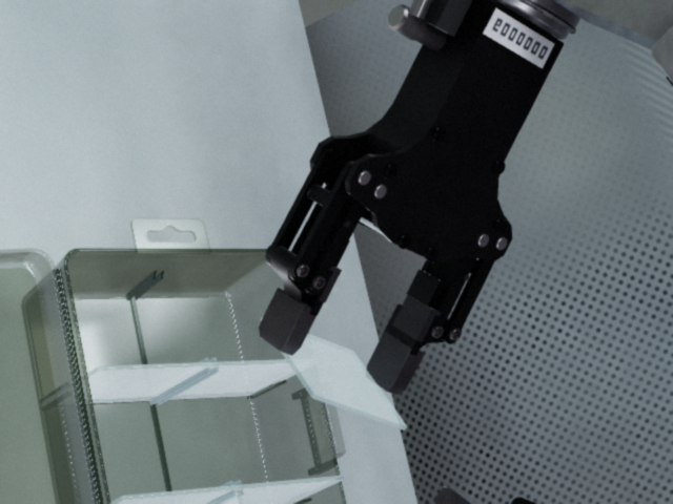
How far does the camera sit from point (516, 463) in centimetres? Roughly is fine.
about 91 cm
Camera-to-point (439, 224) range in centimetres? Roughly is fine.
about 70 cm
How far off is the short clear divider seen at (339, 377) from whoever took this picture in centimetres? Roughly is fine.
about 71 cm
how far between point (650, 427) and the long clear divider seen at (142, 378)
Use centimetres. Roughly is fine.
about 26 cm
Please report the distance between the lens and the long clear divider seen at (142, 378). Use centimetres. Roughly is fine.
about 77 cm
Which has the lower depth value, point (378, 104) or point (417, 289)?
point (417, 289)
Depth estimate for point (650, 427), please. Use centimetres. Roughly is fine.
about 88 cm
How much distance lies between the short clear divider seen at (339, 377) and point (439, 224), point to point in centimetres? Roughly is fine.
about 7 cm
